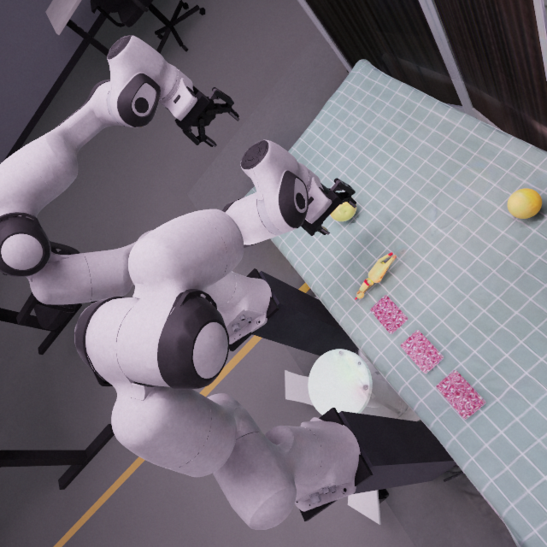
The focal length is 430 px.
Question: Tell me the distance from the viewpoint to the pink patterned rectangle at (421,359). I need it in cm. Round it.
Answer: 95 centimeters.

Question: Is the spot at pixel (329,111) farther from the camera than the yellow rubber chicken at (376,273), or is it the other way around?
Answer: The spot at pixel (329,111).

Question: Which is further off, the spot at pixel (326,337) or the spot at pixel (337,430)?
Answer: The spot at pixel (326,337).

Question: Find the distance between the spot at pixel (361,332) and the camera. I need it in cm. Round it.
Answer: 107 centimeters.

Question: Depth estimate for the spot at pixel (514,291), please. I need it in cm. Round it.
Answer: 89 centimeters.

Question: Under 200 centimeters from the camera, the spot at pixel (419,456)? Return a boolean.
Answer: True

